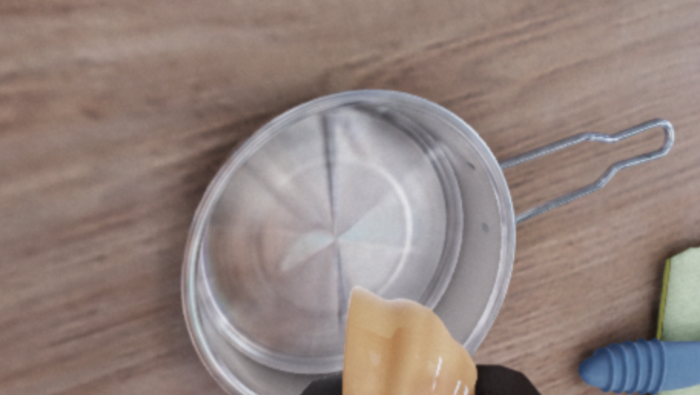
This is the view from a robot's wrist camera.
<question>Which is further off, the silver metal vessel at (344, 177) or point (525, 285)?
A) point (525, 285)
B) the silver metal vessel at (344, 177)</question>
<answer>A</answer>
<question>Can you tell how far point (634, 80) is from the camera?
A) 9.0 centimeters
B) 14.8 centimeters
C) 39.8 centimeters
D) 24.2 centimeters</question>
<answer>D</answer>
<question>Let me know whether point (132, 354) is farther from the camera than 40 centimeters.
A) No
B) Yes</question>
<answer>A</answer>
